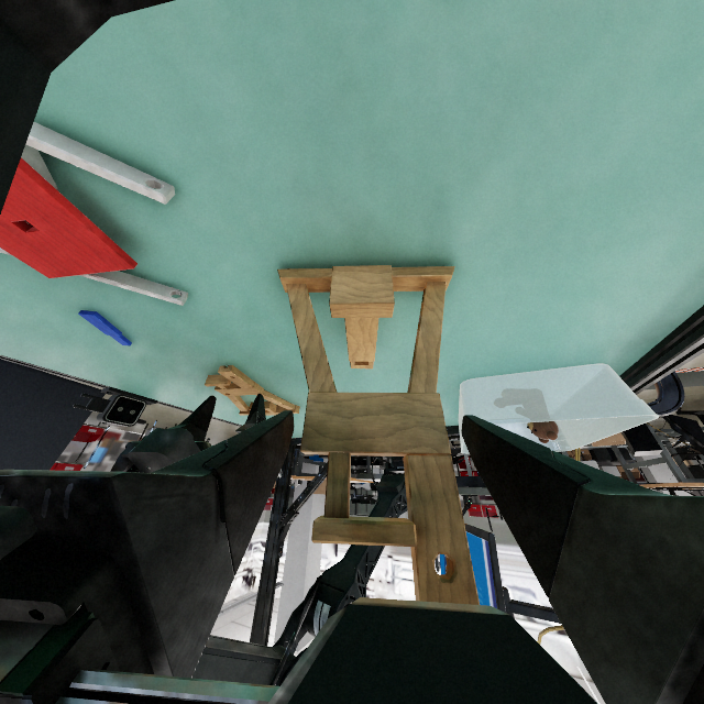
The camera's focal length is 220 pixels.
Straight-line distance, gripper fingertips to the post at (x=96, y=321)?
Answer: 11.5in
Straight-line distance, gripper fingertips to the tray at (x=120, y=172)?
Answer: 7.0in
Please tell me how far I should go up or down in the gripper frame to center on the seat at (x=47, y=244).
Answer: 3.6in up
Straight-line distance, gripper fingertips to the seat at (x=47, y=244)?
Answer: 8.7in
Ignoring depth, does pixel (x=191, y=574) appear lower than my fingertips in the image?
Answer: yes
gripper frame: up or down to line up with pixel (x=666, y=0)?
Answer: up
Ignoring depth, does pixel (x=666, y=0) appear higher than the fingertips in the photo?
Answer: yes
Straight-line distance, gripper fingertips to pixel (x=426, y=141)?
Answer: 5.4in
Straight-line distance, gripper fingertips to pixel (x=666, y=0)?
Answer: 7.1in
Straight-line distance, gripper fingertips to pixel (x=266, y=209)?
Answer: 5.4in
